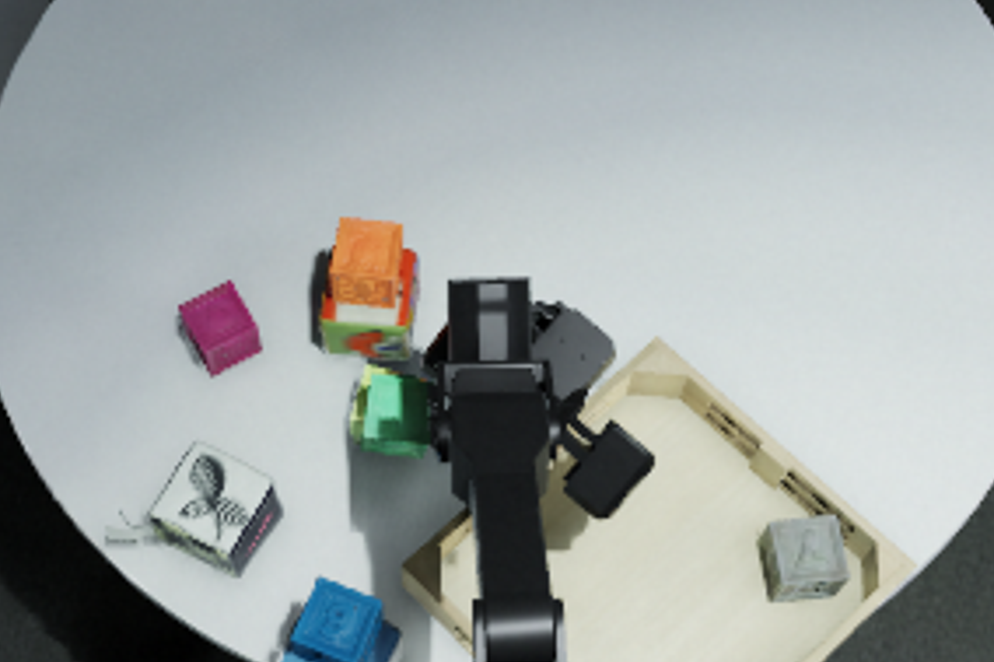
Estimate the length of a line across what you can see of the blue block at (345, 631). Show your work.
True span ≈ 6.2 cm
Endpoints: (301, 612), (374, 643)
Apparent span = √((374 - 301)² + (643 - 612)²) = 79 px
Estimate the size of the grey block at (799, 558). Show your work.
True span ≈ 6.9 cm
Endpoints: (760, 563), (846, 554)
Apparent span = √((846 - 760)² + (563 - 554)²) = 86 px
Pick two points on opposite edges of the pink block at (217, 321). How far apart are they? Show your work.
True span ≈ 7.0 cm
Endpoints: (204, 294), (238, 363)
Apparent span = √((238 - 204)² + (363 - 294)²) = 77 px
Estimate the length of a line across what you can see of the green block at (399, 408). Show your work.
True span ≈ 6.6 cm
Endpoints: (393, 454), (404, 379)
Apparent span = √((404 - 393)² + (454 - 379)²) = 76 px
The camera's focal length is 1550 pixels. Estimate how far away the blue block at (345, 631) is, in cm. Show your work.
Distance from the camera = focal length · true span / apparent span = 1550 · 6.2 / 79 = 121.6 cm
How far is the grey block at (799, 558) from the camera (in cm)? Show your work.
Distance from the camera = focal length · true span / apparent span = 1550 · 6.9 / 86 = 124.4 cm
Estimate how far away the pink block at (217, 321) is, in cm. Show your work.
Distance from the camera = focal length · true span / apparent span = 1550 · 7.0 / 77 = 140.9 cm
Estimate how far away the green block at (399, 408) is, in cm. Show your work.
Distance from the camera = focal length · true span / apparent span = 1550 · 6.6 / 76 = 134.6 cm
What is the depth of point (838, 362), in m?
1.364
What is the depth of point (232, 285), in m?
1.376
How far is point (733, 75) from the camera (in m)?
1.485
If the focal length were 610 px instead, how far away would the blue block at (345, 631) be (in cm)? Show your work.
Distance from the camera = focal length · true span / apparent span = 610 · 6.2 / 79 = 47.9 cm
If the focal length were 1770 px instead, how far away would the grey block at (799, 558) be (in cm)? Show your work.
Distance from the camera = focal length · true span / apparent span = 1770 · 6.9 / 86 = 142.0 cm
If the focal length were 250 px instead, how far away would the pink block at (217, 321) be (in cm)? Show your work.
Distance from the camera = focal length · true span / apparent span = 250 · 7.0 / 77 = 22.7 cm
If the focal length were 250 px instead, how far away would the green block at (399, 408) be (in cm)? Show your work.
Distance from the camera = focal length · true span / apparent span = 250 · 6.6 / 76 = 21.7 cm
